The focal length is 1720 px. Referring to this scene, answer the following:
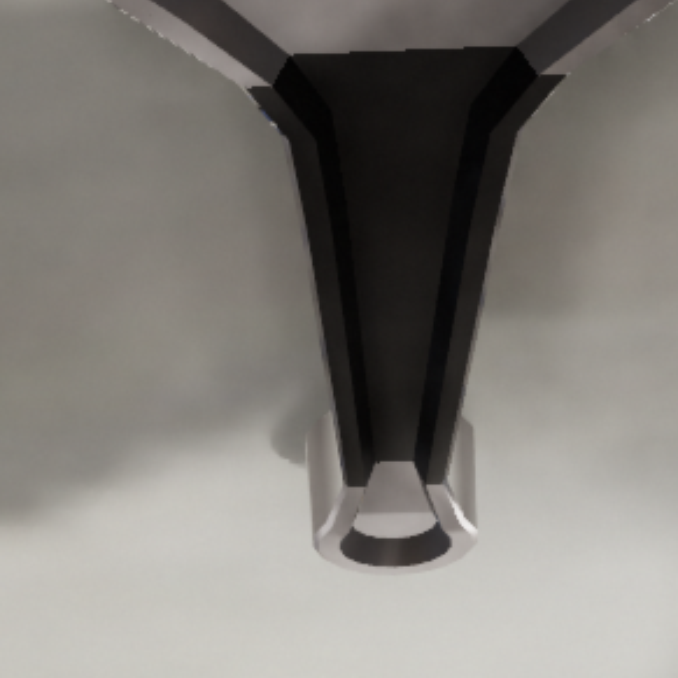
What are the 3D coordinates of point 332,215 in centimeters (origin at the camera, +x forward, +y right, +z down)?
(15.1, -0.1, -1.1)

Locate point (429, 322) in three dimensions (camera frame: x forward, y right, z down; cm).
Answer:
(17.1, 0.9, -0.2)

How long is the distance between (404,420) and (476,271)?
33 mm

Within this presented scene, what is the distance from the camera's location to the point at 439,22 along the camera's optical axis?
133mm

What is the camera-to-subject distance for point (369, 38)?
5.31 inches

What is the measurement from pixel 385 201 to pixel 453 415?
0.03 m

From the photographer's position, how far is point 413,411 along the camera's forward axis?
186mm

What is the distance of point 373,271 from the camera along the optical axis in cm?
16.3

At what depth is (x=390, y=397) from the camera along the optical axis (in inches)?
7.20

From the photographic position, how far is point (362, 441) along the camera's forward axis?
7.31 inches

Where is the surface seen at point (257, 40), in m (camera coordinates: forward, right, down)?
(0.133, -0.006, -0.023)

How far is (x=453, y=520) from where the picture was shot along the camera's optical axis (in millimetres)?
197

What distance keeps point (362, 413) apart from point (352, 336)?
1.5cm

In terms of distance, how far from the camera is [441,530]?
8.00 inches

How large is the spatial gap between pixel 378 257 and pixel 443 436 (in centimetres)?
3.0

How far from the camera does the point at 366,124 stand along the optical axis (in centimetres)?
14.5
